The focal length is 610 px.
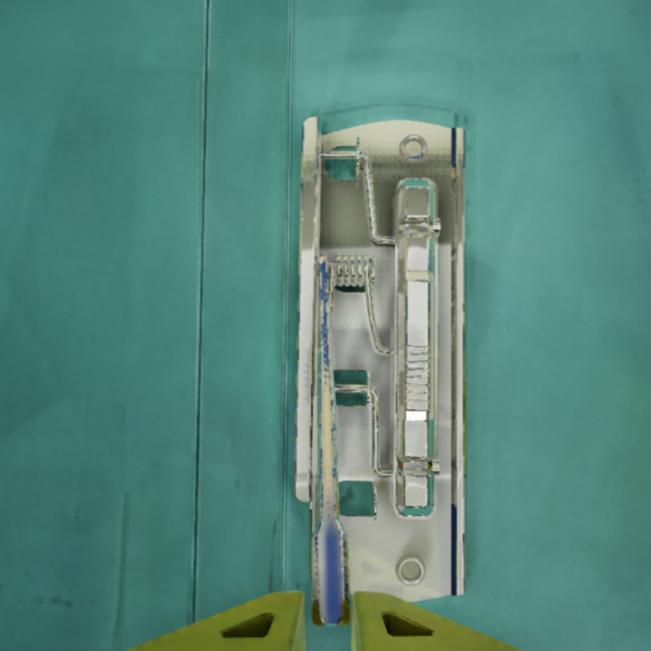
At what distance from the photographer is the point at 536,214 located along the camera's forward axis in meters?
0.13

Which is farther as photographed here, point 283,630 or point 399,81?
point 399,81

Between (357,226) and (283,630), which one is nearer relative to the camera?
(283,630)

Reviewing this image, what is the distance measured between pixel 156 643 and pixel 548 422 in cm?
8.8

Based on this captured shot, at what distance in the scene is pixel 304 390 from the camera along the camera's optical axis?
0.12 m

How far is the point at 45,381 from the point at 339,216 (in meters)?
0.07

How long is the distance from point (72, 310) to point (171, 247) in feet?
0.08

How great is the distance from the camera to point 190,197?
0.429 feet

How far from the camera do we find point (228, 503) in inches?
4.99

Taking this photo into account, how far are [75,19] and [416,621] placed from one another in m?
0.14

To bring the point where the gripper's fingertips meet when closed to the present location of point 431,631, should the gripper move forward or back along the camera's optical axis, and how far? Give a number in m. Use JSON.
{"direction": "back", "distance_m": 0.018}

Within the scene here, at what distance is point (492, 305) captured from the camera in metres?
0.13

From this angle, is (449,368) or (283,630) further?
(449,368)

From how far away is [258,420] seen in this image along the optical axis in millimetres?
128

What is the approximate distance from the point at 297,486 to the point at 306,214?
5.3 cm

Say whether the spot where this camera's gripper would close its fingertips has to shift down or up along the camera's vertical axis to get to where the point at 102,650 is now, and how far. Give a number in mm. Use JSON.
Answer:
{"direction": "down", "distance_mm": 24}

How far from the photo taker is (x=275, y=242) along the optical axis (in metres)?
0.13

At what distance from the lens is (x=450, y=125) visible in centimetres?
13.2

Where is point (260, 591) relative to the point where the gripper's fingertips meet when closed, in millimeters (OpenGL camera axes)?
(-14, -12, -35)

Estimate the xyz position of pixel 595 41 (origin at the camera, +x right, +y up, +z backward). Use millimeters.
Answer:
(59, 62, -133)

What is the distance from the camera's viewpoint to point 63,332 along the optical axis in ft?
0.42

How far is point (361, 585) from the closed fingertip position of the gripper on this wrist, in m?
0.04

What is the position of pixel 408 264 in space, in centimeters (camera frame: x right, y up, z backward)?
(1.6, 1.2, -12.2)

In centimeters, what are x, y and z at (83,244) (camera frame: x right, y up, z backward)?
(-5.1, 1.7, -13.0)

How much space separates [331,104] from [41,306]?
0.248 ft
